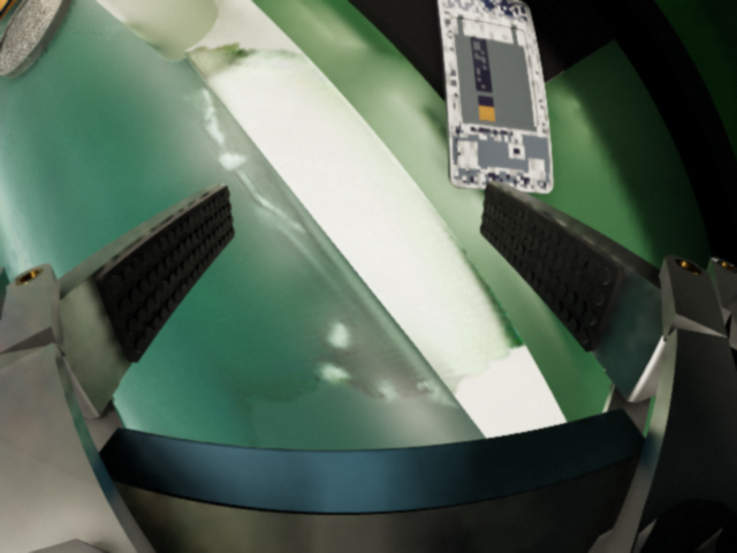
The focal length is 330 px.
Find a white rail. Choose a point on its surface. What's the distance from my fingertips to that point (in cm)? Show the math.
Where the fingertips would meet: at (356, 195), depth ~ 13.2 cm
White rail: at (433, 310), depth ~ 19.5 cm
Ahead = object depth - fingertip depth = 19.5 - 13.2 = 6.3 cm
Right of the fingertips ~ 4.3 cm
Down from the fingertips ~ 5.3 cm
Total distance = sqrt(ahead**2 + right**2 + down**2) = sqrt(6.3**2 + 4.3**2 + 5.3**2) = 9.3 cm
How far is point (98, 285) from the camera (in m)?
0.047
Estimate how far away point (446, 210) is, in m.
0.234
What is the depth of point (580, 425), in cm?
2.2
